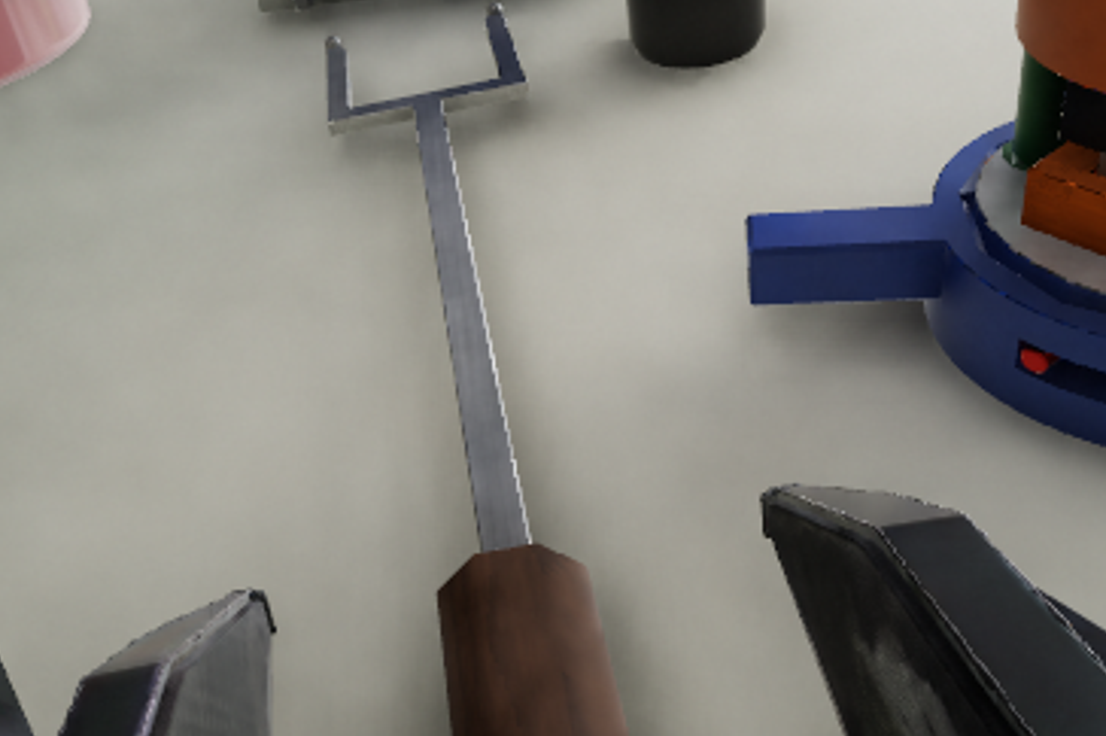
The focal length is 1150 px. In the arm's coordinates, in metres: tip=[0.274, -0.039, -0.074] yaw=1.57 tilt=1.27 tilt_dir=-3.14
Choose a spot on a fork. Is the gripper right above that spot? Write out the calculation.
Fork: at (560, 682)
Where the gripper would land: (533, 724)
Offset right in the picture ~ 0.004 m
Offset up in the picture ~ 0.004 m
Picture right, in the arm's axes = (cos(yaw), sin(yaw)) = (cos(1.57), sin(1.57)) = (0.001, 1.000)
Picture up, in the arm's axes = (-sin(yaw), cos(yaw)) = (-1.000, 0.001)
Move = offset right * picture right + offset up * picture up = 0.004 * (0.001, 1.000) + 0.004 * (-1.000, 0.001) = (-0.004, 0.004) m
Target = tip + move = (0.274, -0.039) + (-0.004, 0.004) = (0.270, -0.035) m
Length of the move = sqrt((-0.004)**2 + 0.004**2) = 0.006 m
Lined up (within 0.02 m)? 0.006 < 0.02, so yes
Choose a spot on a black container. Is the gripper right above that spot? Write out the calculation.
Black container: at (679, 28)
Where the gripper would land: (533, 724)
Offset right in the picture ~ 0.065 m
Offset up in the picture ~ 0.181 m
Picture right, in the arm's axes = (cos(yaw), sin(yaw)) = (cos(1.57), sin(1.57)) = (0.001, 1.000)
Picture up, in the arm's axes = (-sin(yaw), cos(yaw)) = (-1.000, 0.001)
Move = offset right * picture right + offset up * picture up = 0.065 * (0.001, 1.000) + 0.181 * (-1.000, 0.001) = (-0.181, 0.065) m
Target = tip + move = (0.274, -0.039) + (-0.181, 0.065) = (0.093, 0.026) m
Length of the move = sqrt((-0.181)**2 + 0.065**2) = 0.192 m
Lined up (within 0.02 m)? 0.192 >= 0.02, so no
